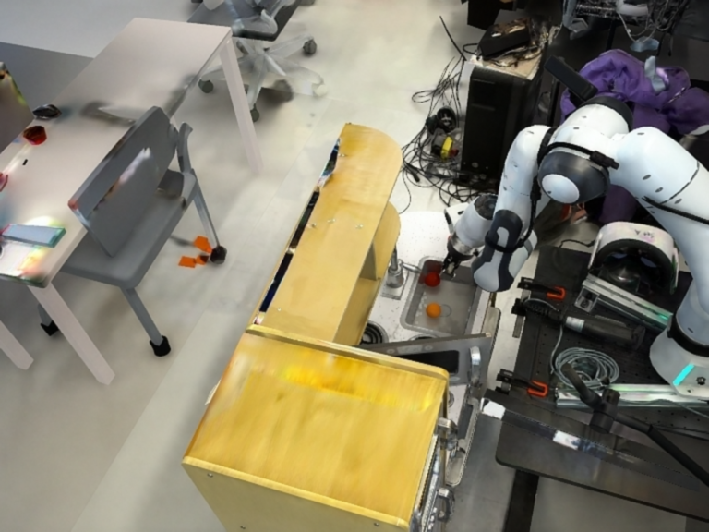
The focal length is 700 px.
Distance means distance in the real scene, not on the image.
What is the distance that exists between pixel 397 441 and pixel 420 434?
0.130ft

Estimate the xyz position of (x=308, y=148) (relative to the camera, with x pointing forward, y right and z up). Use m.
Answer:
(3.117, -0.204, 0.527)

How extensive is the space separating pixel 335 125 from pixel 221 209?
26.92 inches

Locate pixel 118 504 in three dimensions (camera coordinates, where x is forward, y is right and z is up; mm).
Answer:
(2154, -730, -738)

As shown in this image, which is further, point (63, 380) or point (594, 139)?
point (63, 380)

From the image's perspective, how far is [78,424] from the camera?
92.20 inches

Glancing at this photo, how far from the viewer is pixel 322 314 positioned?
1337 mm

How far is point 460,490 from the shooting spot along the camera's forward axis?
6.859 feet

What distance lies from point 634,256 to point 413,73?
2.044 m

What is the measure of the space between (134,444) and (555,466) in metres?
1.437

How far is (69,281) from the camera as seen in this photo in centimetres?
274.4

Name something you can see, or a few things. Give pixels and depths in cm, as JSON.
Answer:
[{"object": "headset", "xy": [644, 251], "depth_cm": 153.0}, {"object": "coiled grey cable", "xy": [577, 353], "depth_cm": 150.9}, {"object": "grey chair", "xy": [116, 242], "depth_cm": 207.8}]

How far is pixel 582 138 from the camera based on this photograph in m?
1.167

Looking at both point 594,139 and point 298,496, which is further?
point 594,139

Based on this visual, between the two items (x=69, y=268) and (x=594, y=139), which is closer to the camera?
(x=594, y=139)

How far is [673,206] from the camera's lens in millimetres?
1133

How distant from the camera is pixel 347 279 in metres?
1.385

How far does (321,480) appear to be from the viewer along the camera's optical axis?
111.2 cm
